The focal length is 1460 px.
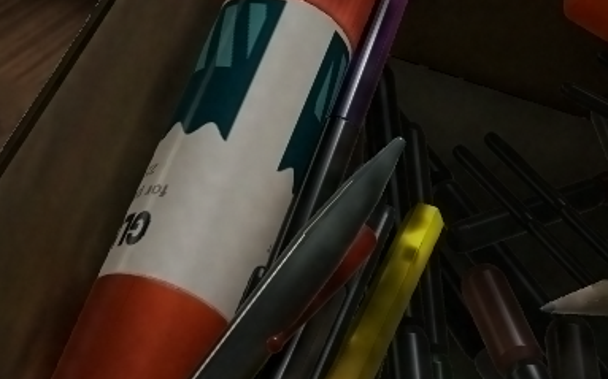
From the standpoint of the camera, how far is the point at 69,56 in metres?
0.224

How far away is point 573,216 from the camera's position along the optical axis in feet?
0.996

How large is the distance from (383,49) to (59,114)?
0.265 ft

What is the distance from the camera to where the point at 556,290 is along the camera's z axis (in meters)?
0.322

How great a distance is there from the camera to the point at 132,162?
264mm

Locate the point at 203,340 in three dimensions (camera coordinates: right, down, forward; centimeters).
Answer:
(-1.7, 2.5, 24.3)

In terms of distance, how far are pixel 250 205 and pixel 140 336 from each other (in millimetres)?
31

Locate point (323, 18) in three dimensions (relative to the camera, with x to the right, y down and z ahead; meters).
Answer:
(0.003, -0.032, 0.271)

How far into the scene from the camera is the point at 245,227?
0.252 m

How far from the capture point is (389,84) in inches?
12.87

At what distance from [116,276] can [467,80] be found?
0.461ft

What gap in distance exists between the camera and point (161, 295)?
24.2cm

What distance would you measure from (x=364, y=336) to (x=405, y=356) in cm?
3.9

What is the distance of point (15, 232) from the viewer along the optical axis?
224mm

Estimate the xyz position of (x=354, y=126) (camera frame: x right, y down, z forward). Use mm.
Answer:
(9, -12, 274)

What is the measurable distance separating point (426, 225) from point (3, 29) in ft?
0.483

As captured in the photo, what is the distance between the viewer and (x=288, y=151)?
261mm
